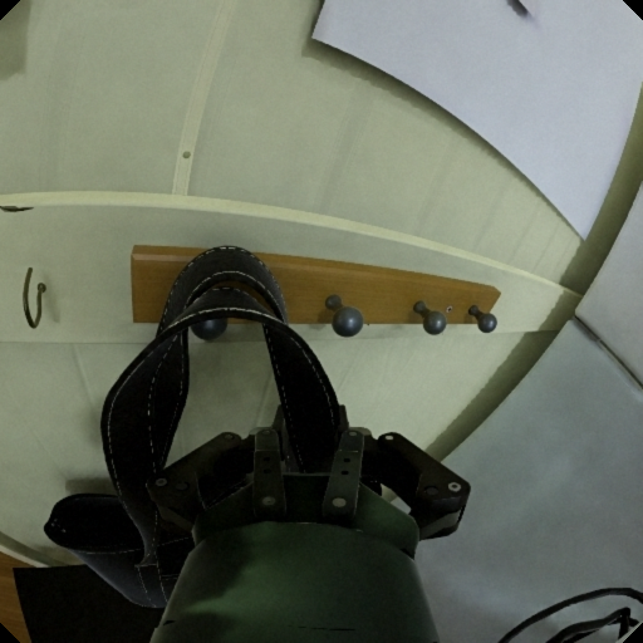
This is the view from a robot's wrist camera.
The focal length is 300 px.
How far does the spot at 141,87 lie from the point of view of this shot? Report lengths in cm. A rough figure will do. The range from the camera to the spot at 141,87 is 10 centimetres.
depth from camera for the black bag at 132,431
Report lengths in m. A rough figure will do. The range from the camera to the black bag at 132,431 is 0.12 metres.
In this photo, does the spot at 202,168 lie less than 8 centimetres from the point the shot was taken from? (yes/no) No.
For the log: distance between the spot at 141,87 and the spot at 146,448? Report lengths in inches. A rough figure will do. The estimated distance from the spot at 146,448 to the spot at 141,87 is 7 inches.
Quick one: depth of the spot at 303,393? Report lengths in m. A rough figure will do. The spot at 303,393 appears at a camera distance of 0.15 metres.
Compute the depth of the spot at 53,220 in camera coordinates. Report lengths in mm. The spot at 53,220 has a depth from the camera of 101 millimetres.
